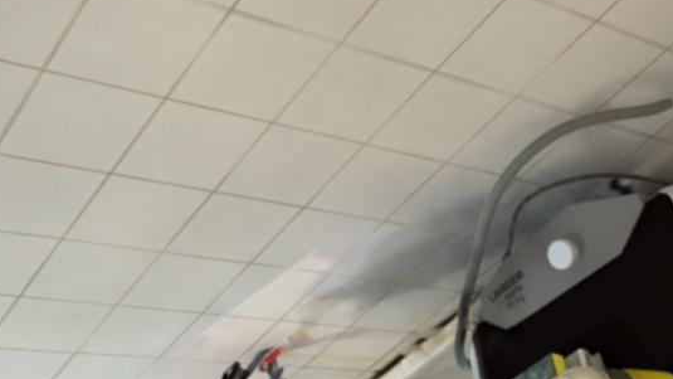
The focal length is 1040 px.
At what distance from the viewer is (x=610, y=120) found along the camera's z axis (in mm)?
1448

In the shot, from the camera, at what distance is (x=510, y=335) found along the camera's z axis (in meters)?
1.63

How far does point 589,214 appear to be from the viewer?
151.6cm

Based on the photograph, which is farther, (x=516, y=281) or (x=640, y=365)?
(x=516, y=281)

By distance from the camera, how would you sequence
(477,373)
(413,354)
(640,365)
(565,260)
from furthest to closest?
(413,354) → (477,373) → (565,260) → (640,365)

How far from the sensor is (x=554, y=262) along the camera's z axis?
1.54 m

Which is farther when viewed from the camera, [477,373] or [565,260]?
[477,373]

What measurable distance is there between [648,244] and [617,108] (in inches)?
7.69

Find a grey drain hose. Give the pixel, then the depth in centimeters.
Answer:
(615,116), 144.8 centimeters

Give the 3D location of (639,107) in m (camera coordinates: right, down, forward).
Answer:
(0.429, -0.116, 1.468)

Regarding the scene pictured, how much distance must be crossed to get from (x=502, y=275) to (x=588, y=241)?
166 mm

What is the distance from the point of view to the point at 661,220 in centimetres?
143.9

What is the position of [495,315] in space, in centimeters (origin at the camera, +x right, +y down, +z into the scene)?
(25.2, 20.0, 164.8)

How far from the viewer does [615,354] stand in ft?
4.80

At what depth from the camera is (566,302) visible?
154.9 cm

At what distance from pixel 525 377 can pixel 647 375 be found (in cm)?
21.1

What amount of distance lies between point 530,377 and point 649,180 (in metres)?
0.40

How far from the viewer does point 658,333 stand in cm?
141.3
